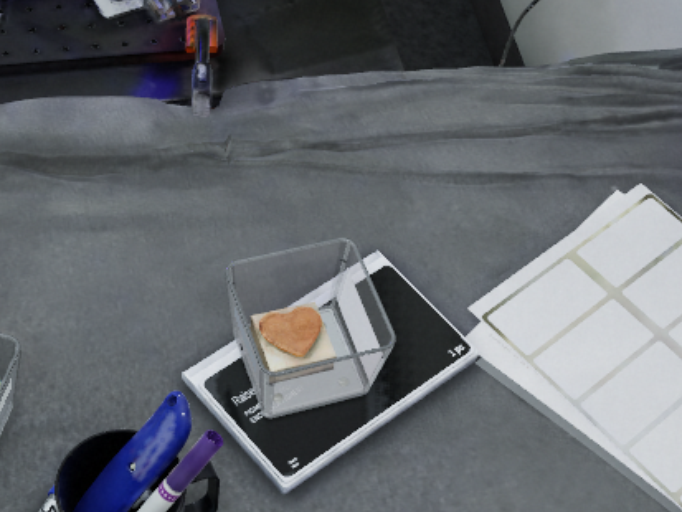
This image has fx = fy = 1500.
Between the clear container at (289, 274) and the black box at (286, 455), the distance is 5.2 inches.
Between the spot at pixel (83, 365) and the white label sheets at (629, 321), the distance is 17.1 inches.
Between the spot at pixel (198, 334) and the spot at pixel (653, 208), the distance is 16.0 inches.
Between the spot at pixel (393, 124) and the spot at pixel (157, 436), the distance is 16.9 inches.
